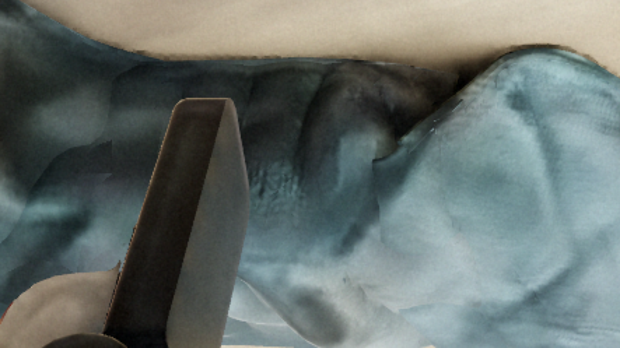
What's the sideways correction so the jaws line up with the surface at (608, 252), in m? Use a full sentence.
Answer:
Lining my fingers up with the surface at (608, 252) takes a sideways move of 0.047 m to the right.
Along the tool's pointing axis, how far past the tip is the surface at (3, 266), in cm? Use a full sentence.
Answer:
Projected onto the approach axis, the distance from the fingertips to the surface at (3, 266) comes to 7.2 cm.
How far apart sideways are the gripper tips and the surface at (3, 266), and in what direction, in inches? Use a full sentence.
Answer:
With respect to the gripper tips, the lateral displacement of the surface at (3, 266) is 4.6 in to the left.
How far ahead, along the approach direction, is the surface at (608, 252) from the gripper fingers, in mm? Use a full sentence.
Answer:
Along the gripper's pointing direction, the surface at (608, 252) lies ahead of the fingertips by 105 mm.
